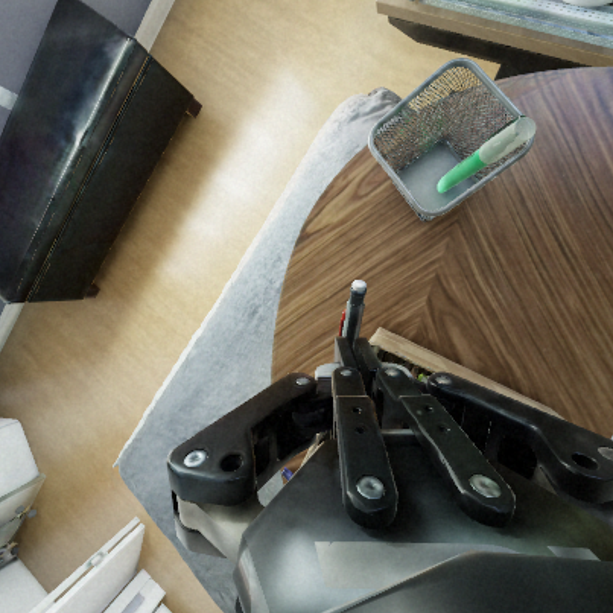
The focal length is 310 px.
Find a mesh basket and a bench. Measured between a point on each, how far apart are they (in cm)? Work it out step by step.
Mesh basket: pixel (409, 178), depth ≈ 35.8 cm
Bench: pixel (107, 130), depth ≈ 121.0 cm
Gap across the image ≈ 104.8 cm
Depth gap = 121.0 - 35.8 = 85.2 cm
Straight-line distance = sqrt(gap across the image^2 + depth gap^2) = sqrt(104.8^2 + 85.2^2) = 135.1 cm
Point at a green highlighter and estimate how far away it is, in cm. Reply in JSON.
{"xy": [469, 168], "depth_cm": 27.9}
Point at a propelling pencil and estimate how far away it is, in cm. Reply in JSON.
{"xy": [355, 304], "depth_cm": 14.8}
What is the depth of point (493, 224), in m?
0.336
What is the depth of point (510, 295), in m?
0.333
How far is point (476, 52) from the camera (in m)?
0.565
